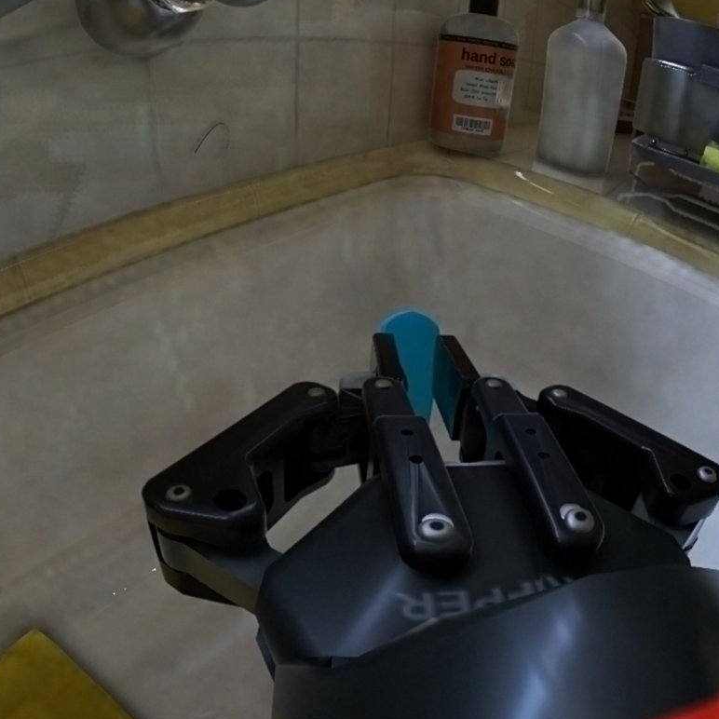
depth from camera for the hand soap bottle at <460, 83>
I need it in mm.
Looks like 350 millimetres.

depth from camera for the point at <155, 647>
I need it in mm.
Looks like 213 millimetres.

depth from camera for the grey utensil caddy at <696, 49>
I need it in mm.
Looks like 247 millimetres.

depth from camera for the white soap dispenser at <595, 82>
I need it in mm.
Looks like 323 millimetres.

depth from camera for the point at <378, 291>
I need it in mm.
Looks like 382 millimetres.

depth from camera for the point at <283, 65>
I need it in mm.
Looks like 262 millimetres.

